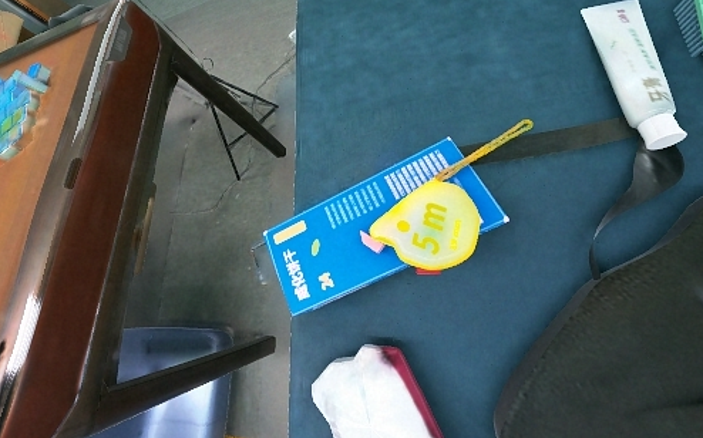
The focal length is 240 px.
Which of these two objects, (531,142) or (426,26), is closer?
(531,142)

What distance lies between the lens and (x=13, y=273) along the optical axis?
0.456 m

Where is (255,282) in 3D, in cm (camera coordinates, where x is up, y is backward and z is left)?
(-30.0, -114.9, 45.5)

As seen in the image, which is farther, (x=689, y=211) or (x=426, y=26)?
(x=426, y=26)

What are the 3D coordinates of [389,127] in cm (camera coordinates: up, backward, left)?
(11.8, -31.1, -4.8)

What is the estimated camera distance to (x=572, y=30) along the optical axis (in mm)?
277

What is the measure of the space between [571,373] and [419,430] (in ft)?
0.394

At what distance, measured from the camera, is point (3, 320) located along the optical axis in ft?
1.411

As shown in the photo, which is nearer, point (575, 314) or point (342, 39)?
point (575, 314)

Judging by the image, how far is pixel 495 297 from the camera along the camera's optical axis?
0.764ft

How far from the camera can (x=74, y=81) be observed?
22.60 inches

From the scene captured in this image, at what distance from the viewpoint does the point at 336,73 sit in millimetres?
357

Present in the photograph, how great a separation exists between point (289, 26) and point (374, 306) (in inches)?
73.60

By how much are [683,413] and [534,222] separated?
0.153m

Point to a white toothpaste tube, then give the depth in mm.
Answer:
[631, 34], 246 mm

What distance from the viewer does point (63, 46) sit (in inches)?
25.11

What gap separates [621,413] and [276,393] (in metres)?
1.128

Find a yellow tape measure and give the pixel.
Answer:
(424, 226)

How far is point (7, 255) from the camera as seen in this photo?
1.559 ft
